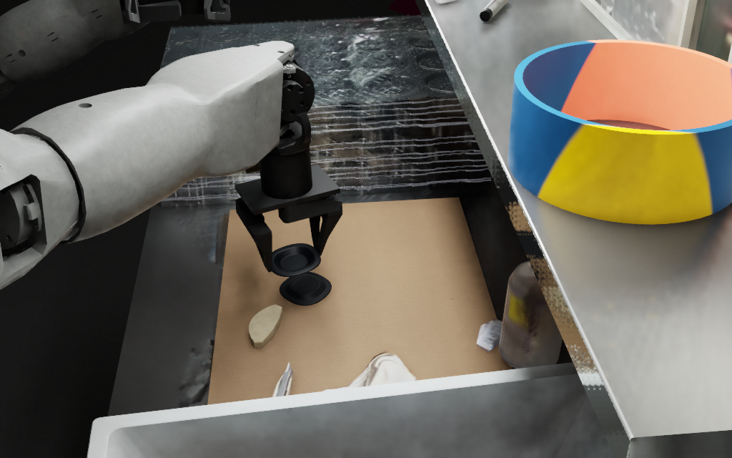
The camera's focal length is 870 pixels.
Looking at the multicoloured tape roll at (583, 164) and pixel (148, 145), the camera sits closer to the multicoloured tape roll at (583, 164).
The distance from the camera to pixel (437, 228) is 1.19 meters.
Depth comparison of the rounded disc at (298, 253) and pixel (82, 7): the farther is pixel (82, 7).
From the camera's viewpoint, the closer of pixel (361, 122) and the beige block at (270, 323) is the beige block at (270, 323).
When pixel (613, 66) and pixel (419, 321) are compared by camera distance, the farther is pixel (419, 321).
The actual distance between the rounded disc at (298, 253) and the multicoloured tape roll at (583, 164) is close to 0.60 meters.
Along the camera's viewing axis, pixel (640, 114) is 0.59 meters out.
